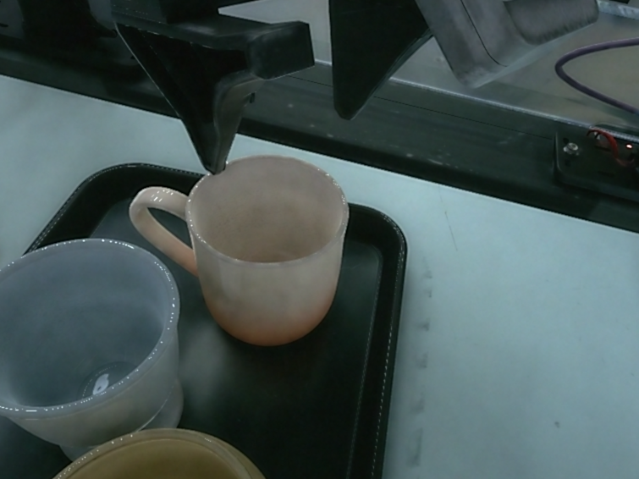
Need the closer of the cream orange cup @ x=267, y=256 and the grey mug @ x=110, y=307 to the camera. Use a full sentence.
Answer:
Between the cream orange cup @ x=267, y=256 and the grey mug @ x=110, y=307, the one that comes first in depth is the grey mug.
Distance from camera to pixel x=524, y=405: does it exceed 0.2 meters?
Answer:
Yes.
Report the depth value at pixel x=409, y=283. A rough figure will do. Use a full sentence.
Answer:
Pixel x=409, y=283 lies at roughly 0.36 meters from the camera.
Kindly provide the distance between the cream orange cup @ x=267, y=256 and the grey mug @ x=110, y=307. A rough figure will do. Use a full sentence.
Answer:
A straight line from the cream orange cup @ x=267, y=256 to the grey mug @ x=110, y=307 would be 0.11 meters long.
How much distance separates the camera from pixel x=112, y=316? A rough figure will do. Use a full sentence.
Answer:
Relative to the camera, pixel x=112, y=316 sits at a depth of 0.28 meters.
